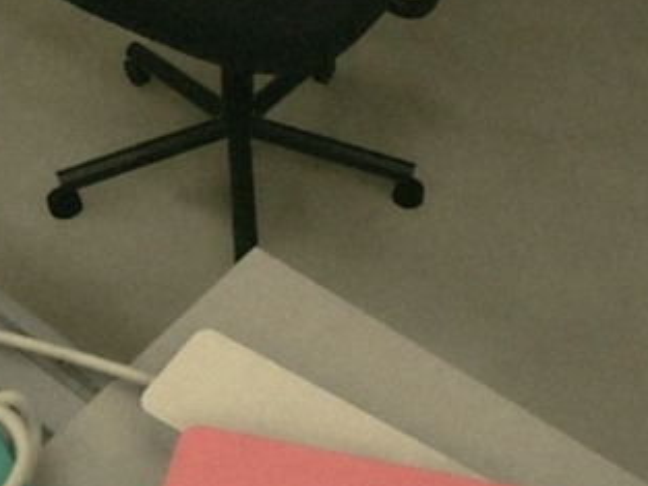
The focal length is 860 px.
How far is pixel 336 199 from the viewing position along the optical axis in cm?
155.2

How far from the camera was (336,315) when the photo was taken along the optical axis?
43.6cm

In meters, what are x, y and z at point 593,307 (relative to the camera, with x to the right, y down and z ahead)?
(0.449, 0.109, 1.430)

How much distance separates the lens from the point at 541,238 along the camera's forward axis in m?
1.524

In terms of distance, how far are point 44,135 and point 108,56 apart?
0.253 meters

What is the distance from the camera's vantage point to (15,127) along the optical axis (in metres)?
1.616

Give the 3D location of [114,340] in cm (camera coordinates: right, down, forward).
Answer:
(-32.0, 15.2, 132.1)

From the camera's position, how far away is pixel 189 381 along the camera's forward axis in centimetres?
36.9

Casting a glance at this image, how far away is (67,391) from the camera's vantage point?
40.3 cm

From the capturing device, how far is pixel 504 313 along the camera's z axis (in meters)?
1.408

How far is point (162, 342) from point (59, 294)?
101.3cm

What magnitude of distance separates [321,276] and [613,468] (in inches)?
41.51

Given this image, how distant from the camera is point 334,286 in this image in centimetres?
142.1

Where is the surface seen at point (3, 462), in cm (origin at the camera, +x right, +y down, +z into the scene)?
(-12.6, 8.7, 33.5)

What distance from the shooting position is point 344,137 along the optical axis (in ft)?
5.454
